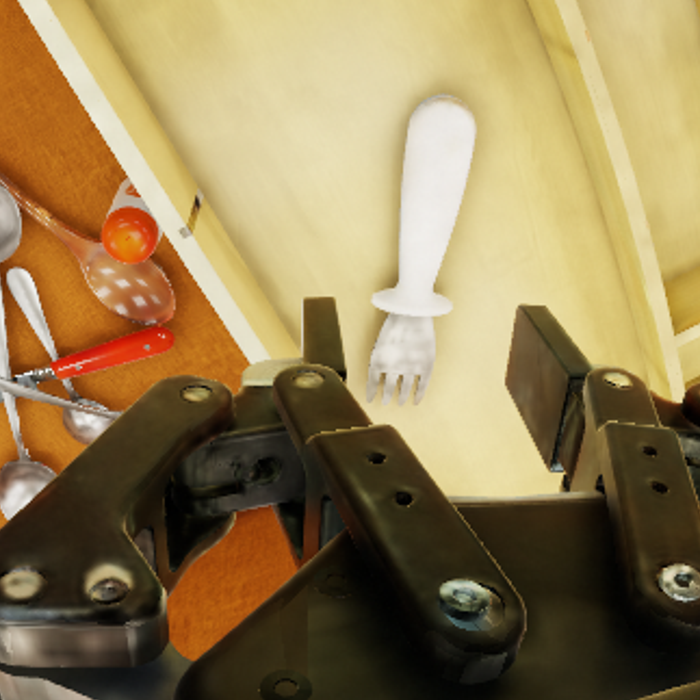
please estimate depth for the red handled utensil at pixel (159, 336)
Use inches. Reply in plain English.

From the viewpoint of this photo, the red handled utensil at pixel (159, 336) is 16.4 inches away.

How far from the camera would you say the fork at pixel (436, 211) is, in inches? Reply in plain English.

From the lens, the fork at pixel (436, 211) is about 10.3 inches away.

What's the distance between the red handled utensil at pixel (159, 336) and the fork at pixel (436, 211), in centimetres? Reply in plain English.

Taking depth into account, the red handled utensil at pixel (159, 336) and the fork at pixel (436, 211) are 21.7 centimetres apart.

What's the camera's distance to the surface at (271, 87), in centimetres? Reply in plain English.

The surface at (271, 87) sits 24.4 centimetres from the camera.

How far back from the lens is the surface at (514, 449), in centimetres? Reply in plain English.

The z-distance from the camera to the surface at (514, 449) is 35.0 centimetres.

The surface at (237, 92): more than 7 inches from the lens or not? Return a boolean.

True

